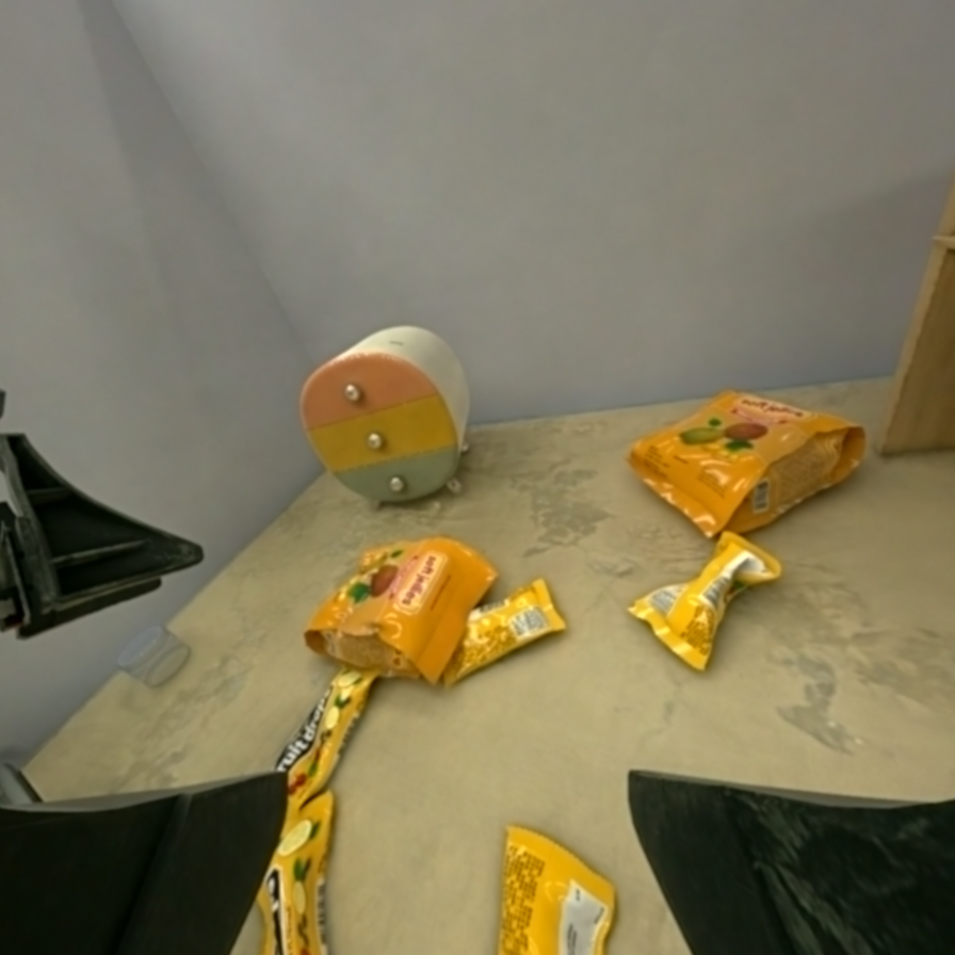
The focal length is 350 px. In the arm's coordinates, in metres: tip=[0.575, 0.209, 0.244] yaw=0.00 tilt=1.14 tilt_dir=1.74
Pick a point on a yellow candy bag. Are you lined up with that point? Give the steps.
Yellow candy bag: at (557, 913)
Spot straight below the gripper: (585, 904)
Gap right in the picture ≈ -0.015 m
Gap up in the picture ≈ -0.003 m
Picture right, in the arm's axes = (cos(yaw), sin(yaw)) = (cos(0.00), sin(0.00)) = (1.000, 0.000)
Picture up, in the arm's axes = (-sin(yaw), cos(yaw)) = (0.000, 1.000)
Move = gap right · picture right + gap up · picture up = -0.015 · (1.000, 0.000) + (-0.003) · (0.000, 1.000) = (-0.015, -0.003) m
New position = tip + move = (0.575, 0.209) + (-0.015, -0.003) = (0.560, 0.206) m
Distance to move = √((-0.015)² + (-0.003)²) = 0.015 m
Lined up (within 0.02 m)? 0.015 < 0.02, so yes
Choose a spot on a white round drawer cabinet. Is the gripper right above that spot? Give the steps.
White round drawer cabinet: at (387, 426)
Spot straight below the gripper: (585, 904)
Gap right in the picture ≈ -0.133 m
Gap up in the picture ≈ 0.413 m
Picture right, in the arm's axes = (cos(yaw), sin(yaw)) = (cos(0.00), sin(0.00)) = (1.000, 0.000)
Picture up, in the arm's axes = (-sin(yaw), cos(yaw)) = (0.000, 1.000)
Move = gap right · picture right + gap up · picture up = -0.133 · (1.000, 0.000) + 0.413 · (0.000, 1.000) = (-0.133, 0.413) m
New position = tip + move = (0.575, 0.209) + (-0.133, 0.413) = (0.442, 0.622) m
Distance to move = √((-0.133)² + 0.413²) = 0.434 m
Lined up (within 0.02 m)? 0.434 ≥ 0.02, so no
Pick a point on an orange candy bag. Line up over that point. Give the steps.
Orange candy bag: at (751, 479)
Spot straight below the gripper: (585, 904)
Gap right in the picture ≈ 0.230 m
Gap up in the picture ≈ 0.230 m
Picture right, in the arm's axes = (cos(yaw), sin(yaw)) = (cos(0.00), sin(0.00)) = (1.000, 0.000)
Picture up, in the arm's axes = (-sin(yaw), cos(yaw)) = (0.000, 1.000)
Move = gap right · picture right + gap up · picture up = 0.230 · (1.000, 0.000) + 0.230 · (0.000, 1.000) = (0.230, 0.230) m
New position = tip + move = (0.575, 0.209) + (0.230, 0.230) = (0.805, 0.439) m
Distance to move = √(0.230² + 0.230²) = 0.325 m
Lined up before moving (within 0.02 m)? 0.325 ≥ 0.02, so no
